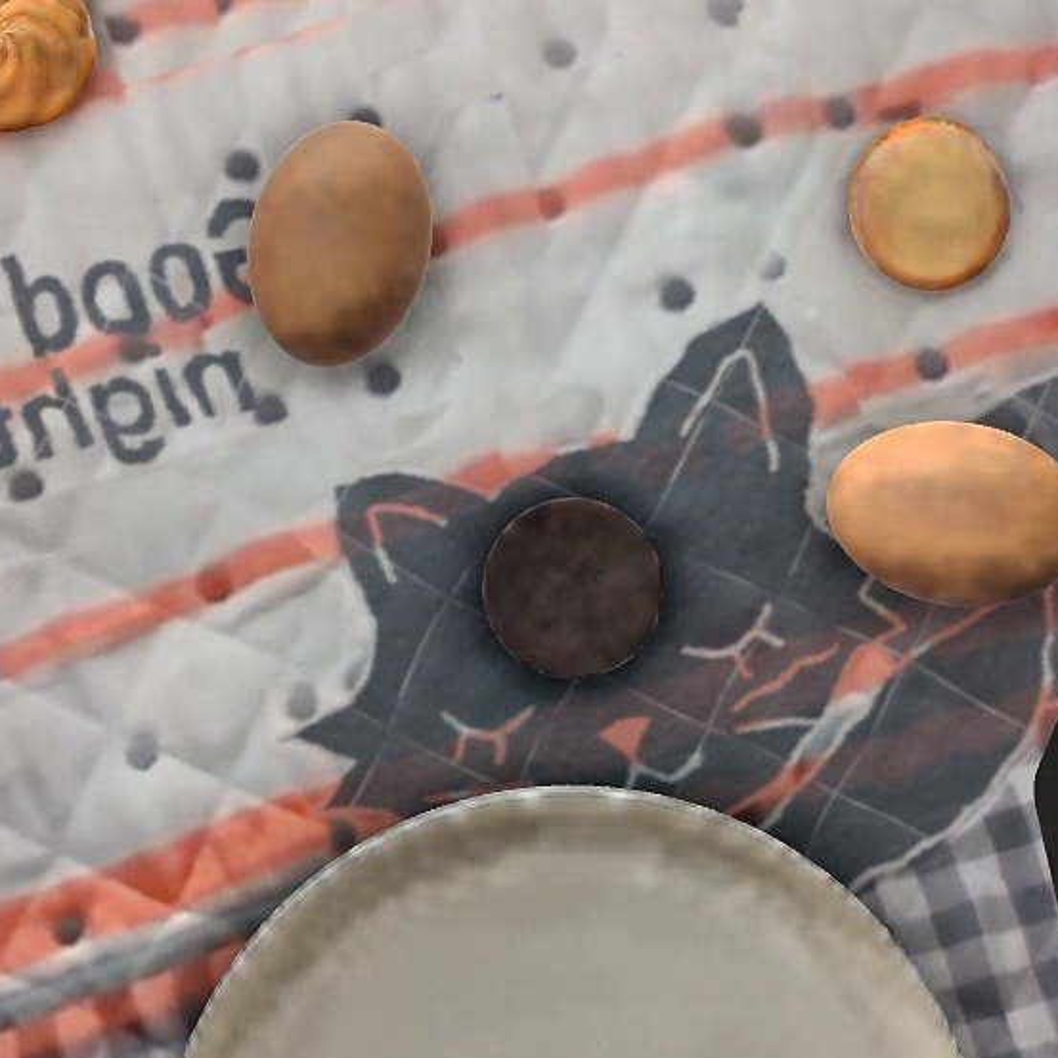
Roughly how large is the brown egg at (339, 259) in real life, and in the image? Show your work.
Real size: about 5.6 cm
Edge pixels: (339, 122), (339, 366)
Size in the image = 366 - 122 = 244 px
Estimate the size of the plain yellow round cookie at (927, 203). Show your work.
Real size: about 4.4 cm
Edge pixels: (890, 128), (967, 282)
Size in the image = sqrt((967 - 890)^2 + (282 - 128)^2) = 172 px
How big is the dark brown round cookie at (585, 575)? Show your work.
Real size: about 4.5 cm
Edge pixels: (509, 652), (637, 524)
Size in the image = sqrt((637 - 509)^2 + (652 - 524)^2) = 181 px
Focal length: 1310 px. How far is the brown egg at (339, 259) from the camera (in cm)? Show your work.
Distance = focal length * real size / size in the image = 1310 * 5.6 / 244 = 30.1 cm
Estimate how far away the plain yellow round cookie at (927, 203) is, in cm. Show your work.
Distance = focal length * real size / size in the image = 1310 * 4.4 / 172 = 33.5 cm
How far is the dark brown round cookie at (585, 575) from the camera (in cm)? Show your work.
Distance = focal length * real size / size in the image = 1310 * 4.5 / 181 = 32.6 cm
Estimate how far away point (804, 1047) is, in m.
0.33
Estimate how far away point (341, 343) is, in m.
0.31
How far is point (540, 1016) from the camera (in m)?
0.33
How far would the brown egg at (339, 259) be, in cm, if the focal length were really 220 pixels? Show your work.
Distance = focal length * real size / size in the image = 220 * 5.6 / 244 = 5.0 cm
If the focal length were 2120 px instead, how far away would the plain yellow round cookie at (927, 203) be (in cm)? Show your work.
Distance = focal length * real size / size in the image = 2120 * 4.4 / 172 = 54.2 cm
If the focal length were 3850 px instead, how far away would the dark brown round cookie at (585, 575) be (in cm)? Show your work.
Distance = focal length * real size / size in the image = 3850 * 4.5 / 181 = 95.7 cm
